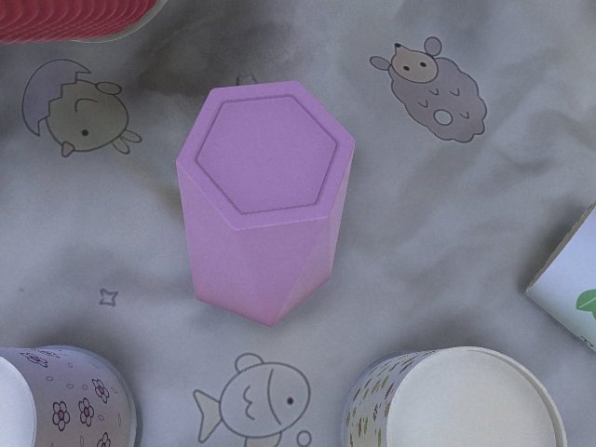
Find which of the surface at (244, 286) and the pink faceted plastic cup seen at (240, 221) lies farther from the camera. surface at (244, 286)
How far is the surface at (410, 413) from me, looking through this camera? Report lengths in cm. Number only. 16.1
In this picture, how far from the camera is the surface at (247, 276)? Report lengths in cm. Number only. 17.7
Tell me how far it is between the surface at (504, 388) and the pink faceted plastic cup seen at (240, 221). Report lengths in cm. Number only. 9.9
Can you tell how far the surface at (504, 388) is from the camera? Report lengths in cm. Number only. 16.4
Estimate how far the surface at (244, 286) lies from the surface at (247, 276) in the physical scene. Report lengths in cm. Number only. 1.3
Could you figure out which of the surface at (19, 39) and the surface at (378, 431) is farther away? surface at (378, 431)
